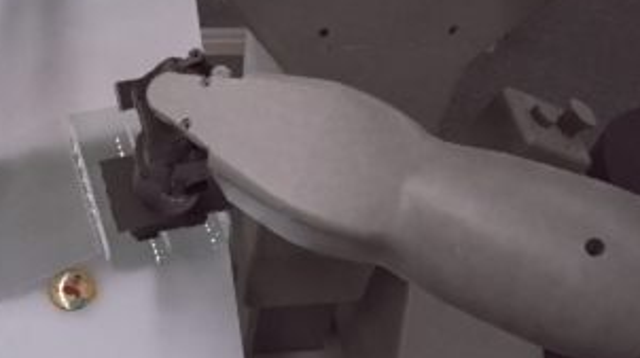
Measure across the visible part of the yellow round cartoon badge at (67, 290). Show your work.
True span ≈ 4.3 cm
Edges: (48, 290), (94, 290)
Span in the image = 94 - 48 = 46 px
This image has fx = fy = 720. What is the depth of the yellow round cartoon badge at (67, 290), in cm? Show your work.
Depth = focal length × true span / span in the image = 720 × 4.3 / 46 = 67.3 cm
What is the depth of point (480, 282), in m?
0.418
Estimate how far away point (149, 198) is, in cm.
58.4
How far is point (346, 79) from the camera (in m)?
0.598
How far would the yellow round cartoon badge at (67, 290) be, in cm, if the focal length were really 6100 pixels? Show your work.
Depth = focal length × true span / span in the image = 6100 × 4.3 / 46 = 570.2 cm
